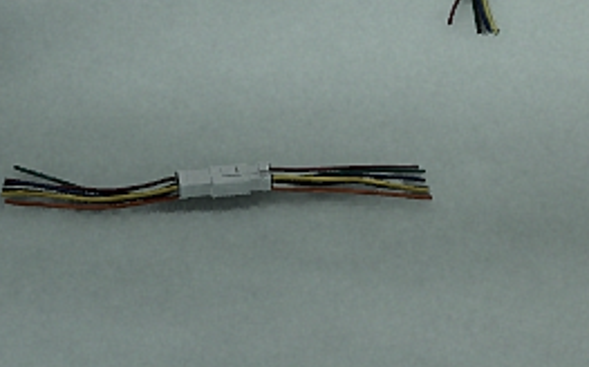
Q: What's the length of the vector from the surface at <363, 191> to the multicolour socket cable near <225, 175>?
A) 0.133 m B) 0.054 m C) 0.085 m
A: B) 0.054 m
Q: Straight-line distance, the surface at <108, 209> to the surface at <298, 191>?
A) 0.072 m B) 0.038 m
A: A) 0.072 m
Q: Give me the depth of the multicolour socket cable near <225, 175>.
A) 1.198 m B) 0.648 m C) 0.350 m
A: B) 0.648 m
Q: If you measured straight from the surface at <310, 189> to the surface at <305, 191> with a ruler, what would you get?
A: 0.002 m
Q: the depth at the surface at <305, 191>?
A) 0.932 m B) 0.330 m C) 0.467 m D) 0.659 m
A: D) 0.659 m
